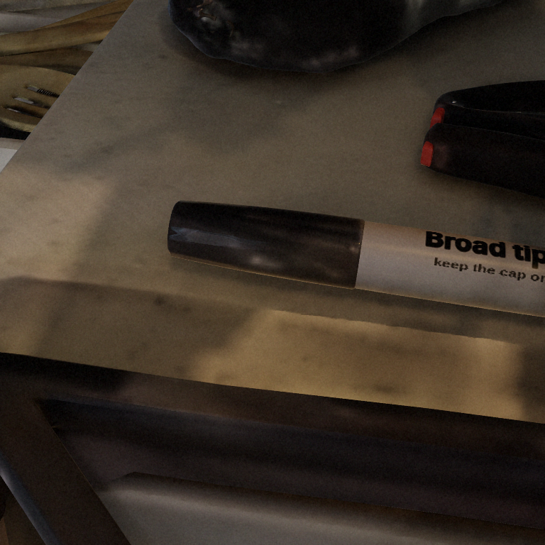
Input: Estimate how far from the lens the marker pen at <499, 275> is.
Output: It's roughly 235 mm from the lens.
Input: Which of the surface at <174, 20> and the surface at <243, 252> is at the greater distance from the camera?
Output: The surface at <174, 20> is deeper.
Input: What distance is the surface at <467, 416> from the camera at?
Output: 168 mm, roughly.
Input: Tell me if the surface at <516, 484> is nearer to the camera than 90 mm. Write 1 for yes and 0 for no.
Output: 0
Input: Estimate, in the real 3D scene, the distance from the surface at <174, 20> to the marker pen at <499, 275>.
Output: The distance is about 204 mm.
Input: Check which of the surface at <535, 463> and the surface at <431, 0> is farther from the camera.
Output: The surface at <431, 0> is further.
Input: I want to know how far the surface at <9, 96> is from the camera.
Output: Somewhere near 573 mm.
